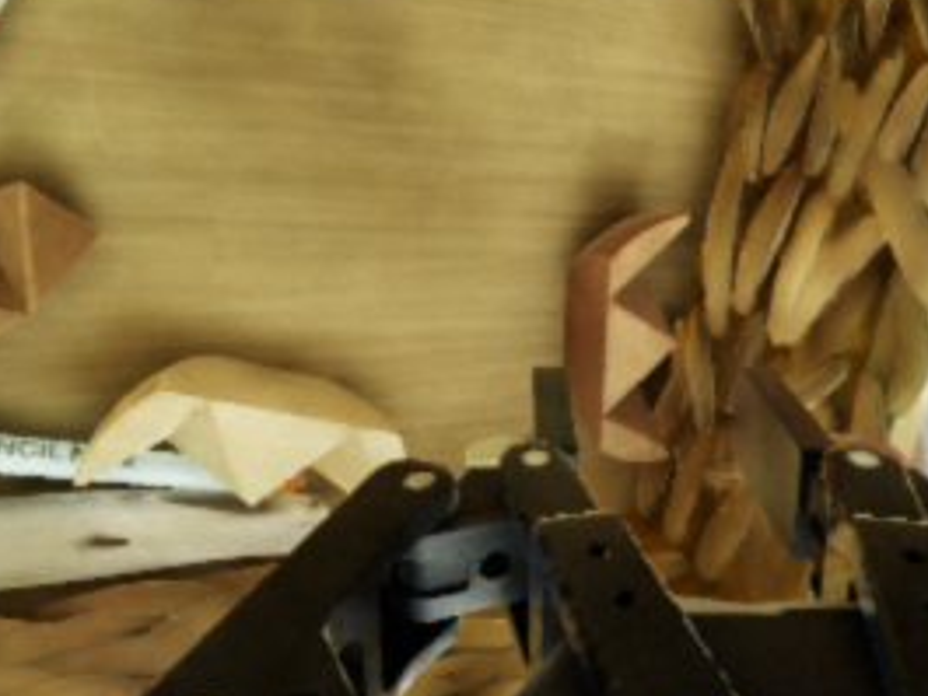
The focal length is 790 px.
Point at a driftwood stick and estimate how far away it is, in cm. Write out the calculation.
Location: (127, 543)
Opposite edges: (36, 496), (46, 583)
Size in the image = sqrt((46 - 36)^2 + (583 - 496)^2) = 88 px
Physical size ≈ 2.0 cm
Distance from the camera = focal length * physical size / size in the image = 790 * 2.0 / 88 = 18.0 cm
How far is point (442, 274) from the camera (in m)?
0.20
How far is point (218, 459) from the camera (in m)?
0.17
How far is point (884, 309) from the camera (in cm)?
17.6
